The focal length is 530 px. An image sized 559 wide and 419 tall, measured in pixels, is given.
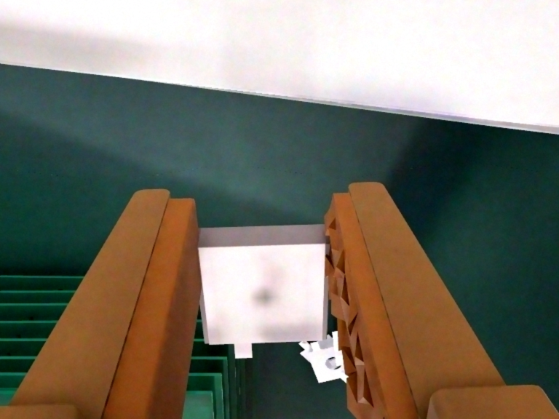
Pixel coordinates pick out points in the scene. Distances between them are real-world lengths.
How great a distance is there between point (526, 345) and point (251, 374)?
110 millimetres

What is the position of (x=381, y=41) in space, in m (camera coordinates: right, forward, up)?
(0.020, 0.105, 0.033)

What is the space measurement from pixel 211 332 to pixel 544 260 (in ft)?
0.522

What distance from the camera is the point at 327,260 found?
0.218ft

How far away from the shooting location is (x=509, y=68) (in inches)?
4.33

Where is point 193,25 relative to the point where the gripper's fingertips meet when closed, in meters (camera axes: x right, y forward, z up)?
(-0.014, 0.033, 0.038)

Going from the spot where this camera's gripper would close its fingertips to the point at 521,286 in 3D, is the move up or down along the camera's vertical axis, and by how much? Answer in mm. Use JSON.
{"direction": "down", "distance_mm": 26}

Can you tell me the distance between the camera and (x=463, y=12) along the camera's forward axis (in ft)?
0.339

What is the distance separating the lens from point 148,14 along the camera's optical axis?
100 mm

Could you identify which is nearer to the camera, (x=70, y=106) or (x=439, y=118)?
(x=439, y=118)

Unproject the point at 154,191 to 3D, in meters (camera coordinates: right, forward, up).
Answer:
(-0.015, 0.065, 0.002)

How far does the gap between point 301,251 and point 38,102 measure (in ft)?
0.404

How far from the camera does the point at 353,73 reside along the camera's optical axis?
10.9cm

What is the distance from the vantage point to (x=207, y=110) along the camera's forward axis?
16.1cm

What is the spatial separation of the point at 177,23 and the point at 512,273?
0.498ft

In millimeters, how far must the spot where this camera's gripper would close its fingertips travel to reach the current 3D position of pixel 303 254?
6

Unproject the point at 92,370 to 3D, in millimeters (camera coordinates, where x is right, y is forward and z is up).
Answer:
(-14, 40, -12)

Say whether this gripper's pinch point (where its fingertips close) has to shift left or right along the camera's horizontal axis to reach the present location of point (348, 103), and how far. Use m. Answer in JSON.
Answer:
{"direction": "right", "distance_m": 0.017}

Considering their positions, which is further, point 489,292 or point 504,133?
point 489,292

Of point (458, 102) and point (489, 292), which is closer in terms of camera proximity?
point (458, 102)

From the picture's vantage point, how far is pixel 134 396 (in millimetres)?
39

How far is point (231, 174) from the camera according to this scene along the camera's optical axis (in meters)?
0.171

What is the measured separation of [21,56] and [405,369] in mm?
96

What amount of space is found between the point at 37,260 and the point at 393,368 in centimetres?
17.1

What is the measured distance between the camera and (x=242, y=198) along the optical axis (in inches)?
6.92

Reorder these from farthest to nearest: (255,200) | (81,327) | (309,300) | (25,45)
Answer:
(255,200)
(25,45)
(309,300)
(81,327)

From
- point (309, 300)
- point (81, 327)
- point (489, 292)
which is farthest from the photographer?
point (489, 292)
